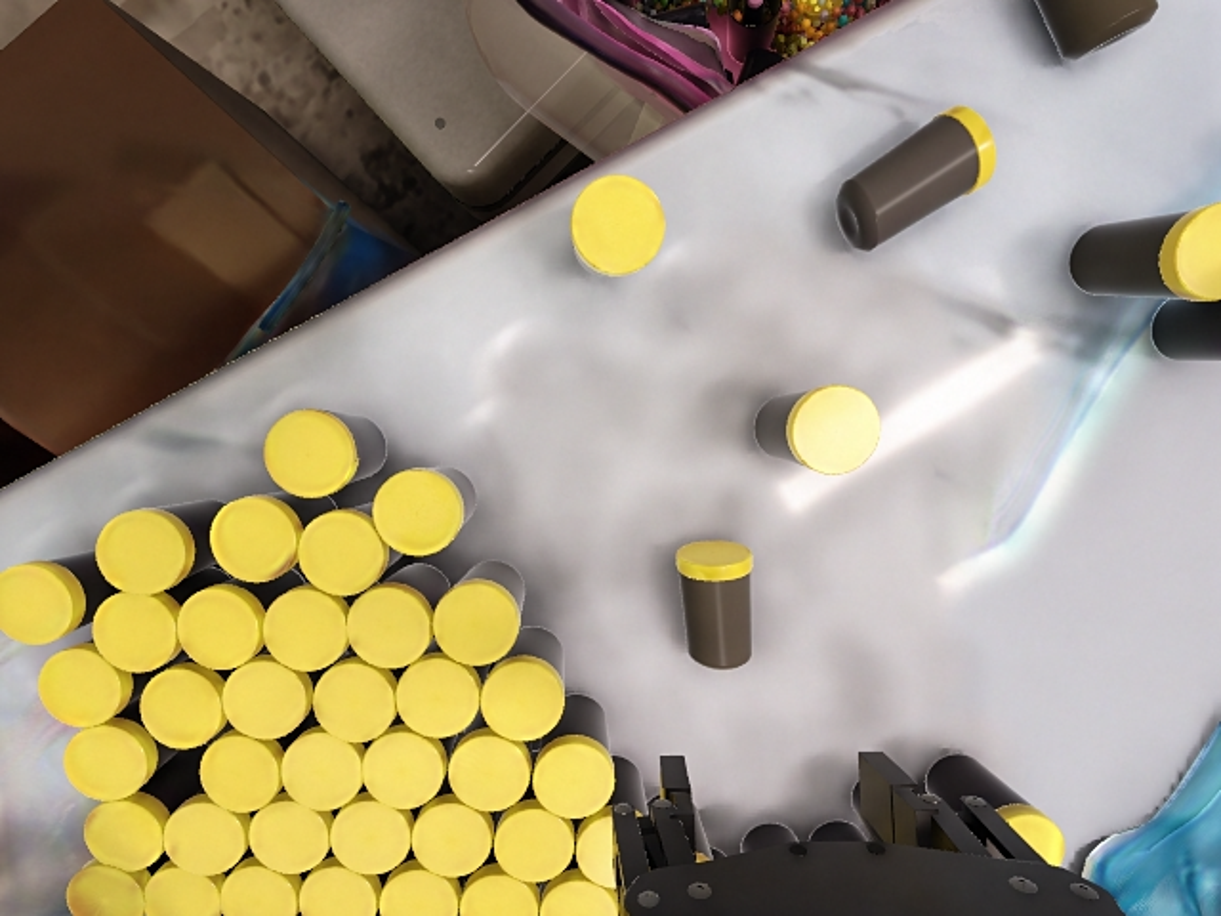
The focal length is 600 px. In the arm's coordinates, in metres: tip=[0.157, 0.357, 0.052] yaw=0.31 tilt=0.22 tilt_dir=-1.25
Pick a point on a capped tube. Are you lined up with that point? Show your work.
Capped tube: pixel (706, 586)
Spot straight below the gripper: (726, 657)
Offset right in the picture ≈ -0.010 m
Offset up in the picture ≈ 0.032 m
Picture right, in the arm's axes = (cos(yaw), sin(yaw)) = (cos(0.31), sin(0.31)) = (0.952, 0.305)
Picture up, in the arm's axes = (-sin(yaw), cos(yaw)) = (-0.305, 0.952)
Move = offset right × picture right + offset up × picture up = -0.010 × (0.952, 0.305) + 0.032 × (-0.305, 0.952) = (-0.019, 0.027) m
New position = tip + move = (0.157, 0.357) + (-0.019, 0.027) = (0.138, 0.384) m
Distance to move = √((-0.019)² + 0.027²) = 0.033 m
Lined up (within 0.02 m)? 0.033 ≥ 0.02, so no
